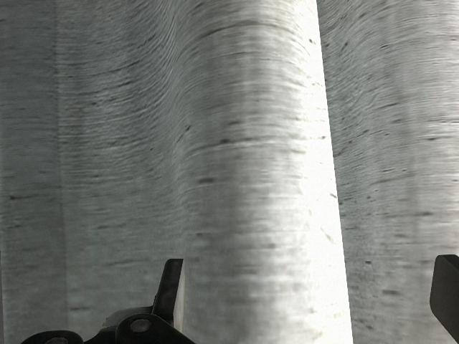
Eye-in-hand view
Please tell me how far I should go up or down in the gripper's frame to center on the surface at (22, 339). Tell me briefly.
Move the gripper 9.1 cm down.
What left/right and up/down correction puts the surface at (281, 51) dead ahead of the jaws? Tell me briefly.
0.5 cm left and 7.7 cm up, roughly.
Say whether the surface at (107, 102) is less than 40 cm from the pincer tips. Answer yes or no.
Yes
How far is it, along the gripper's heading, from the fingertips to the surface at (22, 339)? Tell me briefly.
Roughly 9.0 cm ahead of the tips.
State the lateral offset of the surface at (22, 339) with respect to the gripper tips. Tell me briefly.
Should be 14.8 cm left.
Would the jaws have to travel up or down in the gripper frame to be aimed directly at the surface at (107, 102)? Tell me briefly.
It's up.
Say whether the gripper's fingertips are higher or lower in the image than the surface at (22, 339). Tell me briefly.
In the image, the gripper's fingertips appear higher than the surface at (22, 339).
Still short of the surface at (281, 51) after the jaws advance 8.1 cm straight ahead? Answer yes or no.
No
